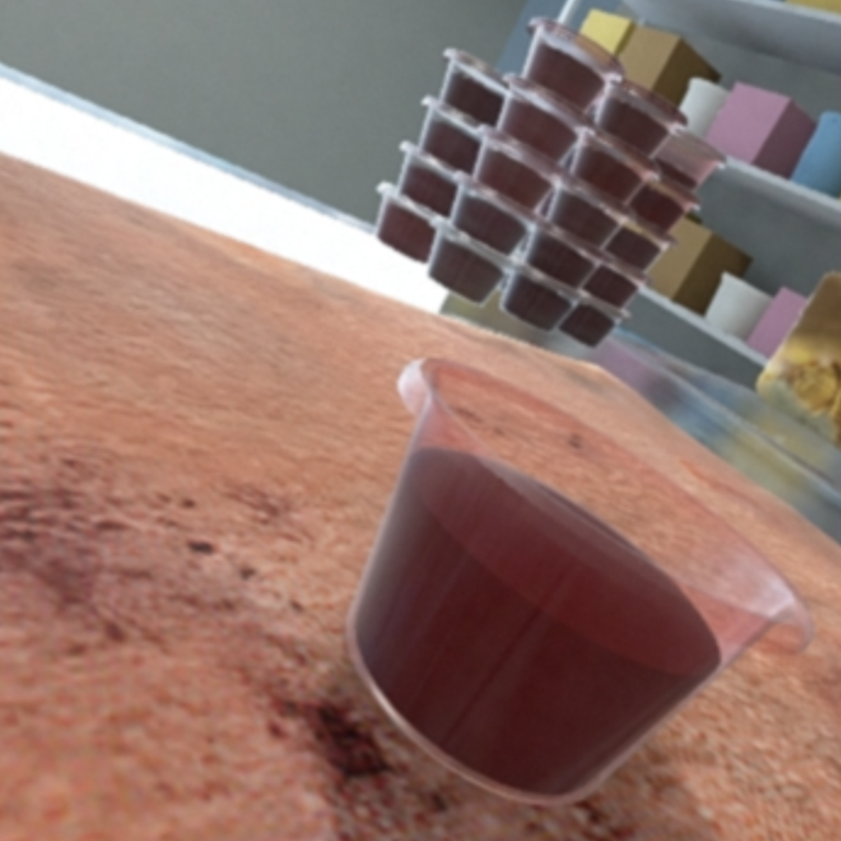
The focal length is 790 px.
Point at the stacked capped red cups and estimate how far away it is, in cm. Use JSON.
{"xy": [481, 220], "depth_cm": 34.7}
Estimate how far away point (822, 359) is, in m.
0.679
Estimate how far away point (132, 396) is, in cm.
10.4
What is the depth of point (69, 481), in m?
0.080
